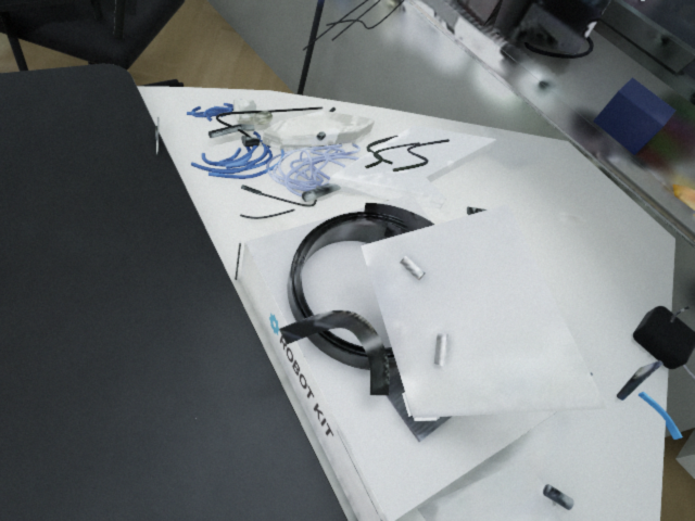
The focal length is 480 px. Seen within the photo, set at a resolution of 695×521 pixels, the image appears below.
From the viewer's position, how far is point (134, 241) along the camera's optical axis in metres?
0.764

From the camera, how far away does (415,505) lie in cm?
56.4

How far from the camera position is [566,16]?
1.243 m

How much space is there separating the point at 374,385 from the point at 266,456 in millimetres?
181

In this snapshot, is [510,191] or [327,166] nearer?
[327,166]

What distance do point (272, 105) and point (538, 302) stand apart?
0.758m

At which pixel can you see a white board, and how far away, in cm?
(501, 307), 55.3 cm

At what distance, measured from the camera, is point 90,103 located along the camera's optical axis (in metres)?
0.903

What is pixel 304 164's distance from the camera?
0.975 metres

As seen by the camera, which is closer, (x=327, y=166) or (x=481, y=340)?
(x=481, y=340)

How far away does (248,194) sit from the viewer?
903 millimetres

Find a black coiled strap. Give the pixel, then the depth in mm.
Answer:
(351, 225), 725 mm

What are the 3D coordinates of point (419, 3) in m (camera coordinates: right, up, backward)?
(0.227, 0.807, -1.501)

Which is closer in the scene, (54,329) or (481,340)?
(481,340)

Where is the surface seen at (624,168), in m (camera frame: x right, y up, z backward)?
(0.719, 0.238, -1.238)

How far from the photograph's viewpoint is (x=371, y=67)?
1.782m

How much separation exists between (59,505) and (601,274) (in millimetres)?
1025

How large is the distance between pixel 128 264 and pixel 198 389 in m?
0.231

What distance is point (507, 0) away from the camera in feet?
4.393
